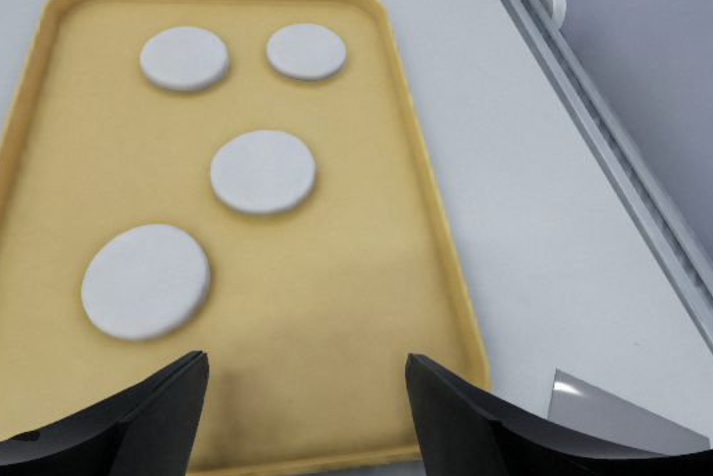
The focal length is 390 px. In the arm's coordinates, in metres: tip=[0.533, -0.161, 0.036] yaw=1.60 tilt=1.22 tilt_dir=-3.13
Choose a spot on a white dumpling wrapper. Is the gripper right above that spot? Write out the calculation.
White dumpling wrapper: at (135, 290)
Going straight down, the gripper lands at: (304, 369)
Offset right in the picture ≈ -0.076 m
Offset up in the picture ≈ 0.033 m
Picture right, in the arm's axes = (cos(yaw), sin(yaw)) = (cos(1.60), sin(1.60)) = (-0.029, 1.000)
Picture up, in the arm's axes = (-sin(yaw), cos(yaw)) = (-1.000, -0.029)
Move = offset right · picture right + offset up · picture up = -0.076 · (-0.029, 1.000) + 0.033 · (-1.000, -0.029) = (-0.031, -0.077) m
Target = tip + move = (0.533, -0.161) + (-0.031, -0.077) = (0.502, -0.238) m
Length of the move = √((-0.031)² + (-0.077)²) = 0.083 m
Lined up (within 0.02 m)? 0.083 ≥ 0.02, so no
